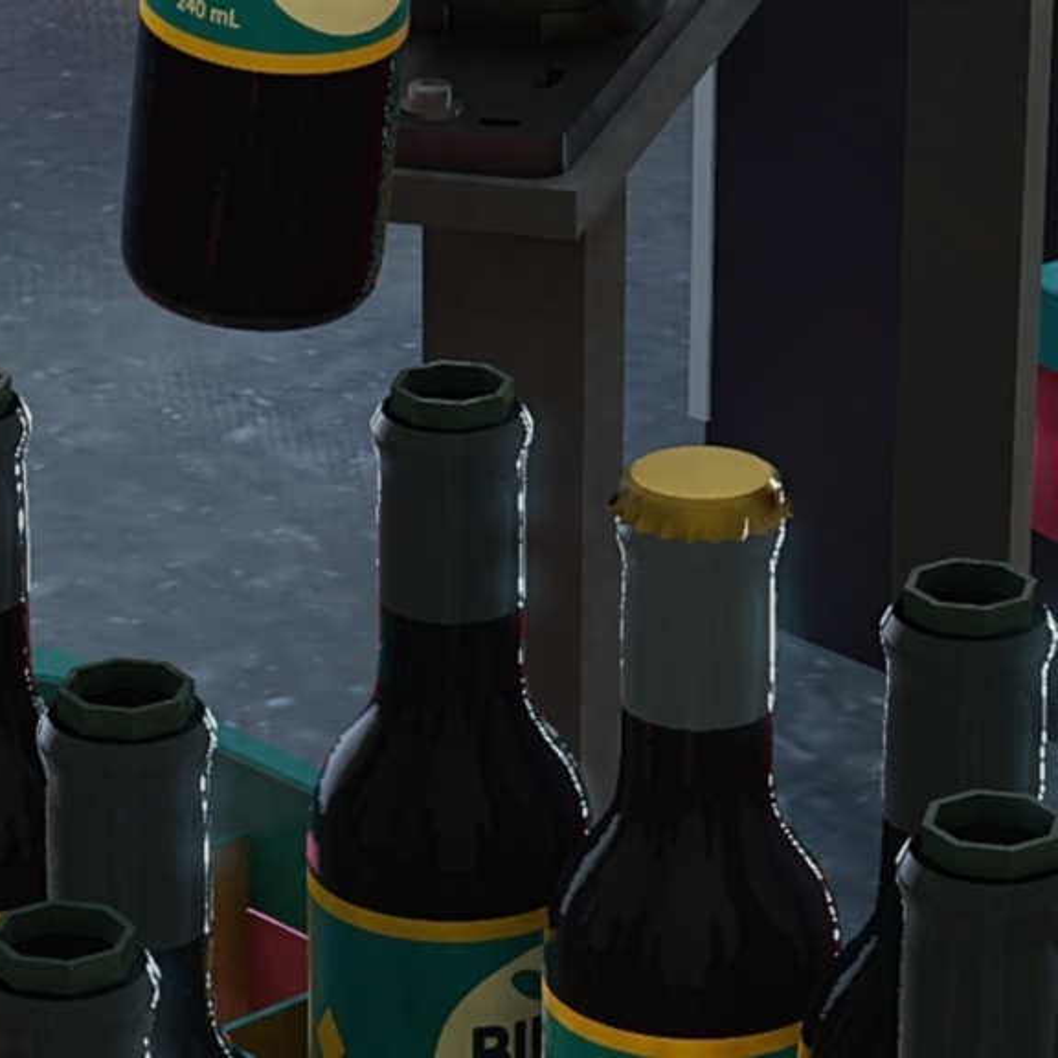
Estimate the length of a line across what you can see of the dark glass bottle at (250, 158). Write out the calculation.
Real size ≈ 5.2 cm
Opposite edges: (127, 148), (392, 171)
Size in pixels = √((392 − 127)² + (171 − 148)²) = 266 px
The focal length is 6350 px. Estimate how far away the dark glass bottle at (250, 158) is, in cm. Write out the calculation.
Depth = focal length × real size ÷ size in pixels = 6350 × 5.2 ÷ 266 = 124.1 cm
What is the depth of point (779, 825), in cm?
109.3
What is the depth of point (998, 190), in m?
2.191
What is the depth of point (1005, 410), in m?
2.220
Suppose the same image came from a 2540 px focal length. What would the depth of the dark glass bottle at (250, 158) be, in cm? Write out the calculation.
Depth = focal length × real size ÷ size in pixels = 2540 × 5.2 ÷ 266 = 49.7 cm
